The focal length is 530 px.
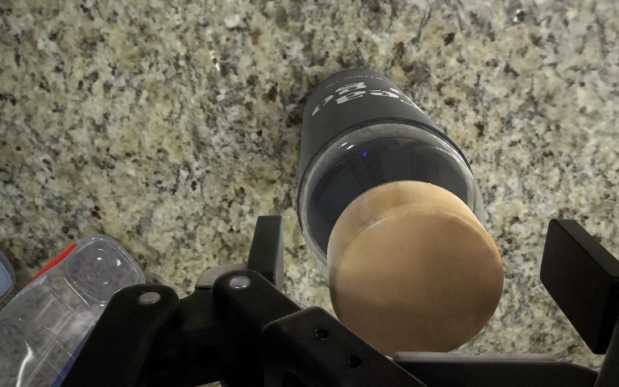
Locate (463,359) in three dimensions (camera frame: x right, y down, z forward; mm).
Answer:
(28, 30, 98)

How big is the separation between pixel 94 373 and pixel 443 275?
96mm

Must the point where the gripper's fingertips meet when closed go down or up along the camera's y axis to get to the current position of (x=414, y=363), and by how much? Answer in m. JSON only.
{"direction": "down", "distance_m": 0.018}

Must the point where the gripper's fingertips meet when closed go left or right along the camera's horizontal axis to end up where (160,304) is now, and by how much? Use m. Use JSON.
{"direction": "left", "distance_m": 0.061}

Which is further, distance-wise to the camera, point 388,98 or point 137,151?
point 137,151

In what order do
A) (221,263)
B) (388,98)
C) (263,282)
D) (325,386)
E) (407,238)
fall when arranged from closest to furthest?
(325,386) → (263,282) → (407,238) → (388,98) → (221,263)

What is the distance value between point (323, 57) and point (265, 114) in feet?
0.180

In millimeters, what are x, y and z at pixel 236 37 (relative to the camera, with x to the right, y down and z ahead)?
(-48, -102, 349)

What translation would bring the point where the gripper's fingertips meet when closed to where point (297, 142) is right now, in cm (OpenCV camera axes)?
(-3.9, -4.8, 20.1)

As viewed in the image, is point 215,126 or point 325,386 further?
point 215,126

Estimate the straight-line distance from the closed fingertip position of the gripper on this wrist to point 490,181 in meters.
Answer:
0.233

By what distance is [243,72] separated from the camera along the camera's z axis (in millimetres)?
356

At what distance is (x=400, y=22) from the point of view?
34.5 centimetres

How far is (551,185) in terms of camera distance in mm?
383

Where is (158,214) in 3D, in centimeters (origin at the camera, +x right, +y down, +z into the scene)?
(-11.1, 1.5, 39.1)

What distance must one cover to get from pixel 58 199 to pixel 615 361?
381mm

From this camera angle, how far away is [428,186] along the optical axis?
160 millimetres

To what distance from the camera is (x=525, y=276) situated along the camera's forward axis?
1.338 ft

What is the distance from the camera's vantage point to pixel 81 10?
34.3 centimetres

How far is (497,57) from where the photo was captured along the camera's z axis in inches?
13.89

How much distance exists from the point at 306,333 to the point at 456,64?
0.301 m

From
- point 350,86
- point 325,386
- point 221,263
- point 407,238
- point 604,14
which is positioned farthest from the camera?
point 221,263

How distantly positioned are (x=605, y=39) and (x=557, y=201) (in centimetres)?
11.4

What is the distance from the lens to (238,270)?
120mm

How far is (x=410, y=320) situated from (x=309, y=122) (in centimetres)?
14.6

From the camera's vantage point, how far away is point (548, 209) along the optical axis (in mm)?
389
